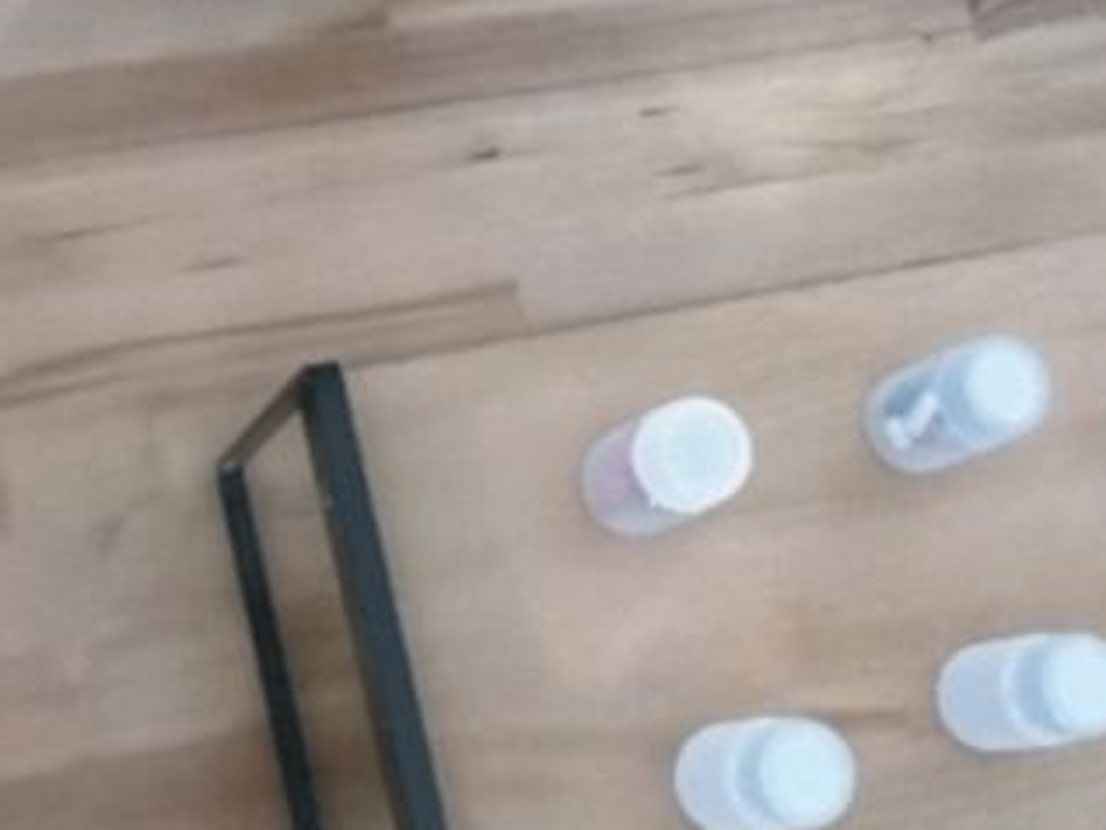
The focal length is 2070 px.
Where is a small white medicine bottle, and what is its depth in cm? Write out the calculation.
Pixel: (964, 705)
Edge pixels: (990, 641), (1001, 749)
Span in pixels = sqrt((1001 - 990)^2 + (749 - 641)^2) = 109 px
True span ≈ 3.4 cm
Depth = focal length * true span / span in pixels = 2070 * 3.4 / 109 = 64.6 cm
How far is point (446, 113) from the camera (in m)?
0.83
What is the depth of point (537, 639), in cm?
64.3
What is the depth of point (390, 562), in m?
0.64
